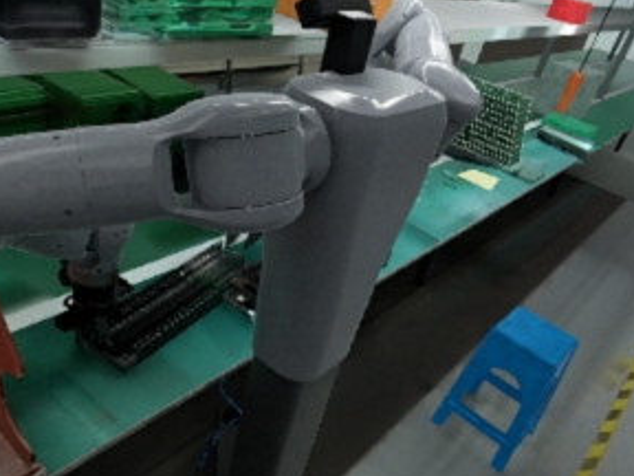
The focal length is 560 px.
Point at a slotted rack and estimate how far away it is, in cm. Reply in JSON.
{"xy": [170, 309], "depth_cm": 108.0}
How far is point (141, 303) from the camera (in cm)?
107.8
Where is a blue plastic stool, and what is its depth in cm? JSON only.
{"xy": [531, 342], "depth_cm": 175.8}
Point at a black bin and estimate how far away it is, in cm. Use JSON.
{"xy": [5, 16], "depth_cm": 75.7}
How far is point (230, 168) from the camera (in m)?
0.499
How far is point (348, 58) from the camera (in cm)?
63.6
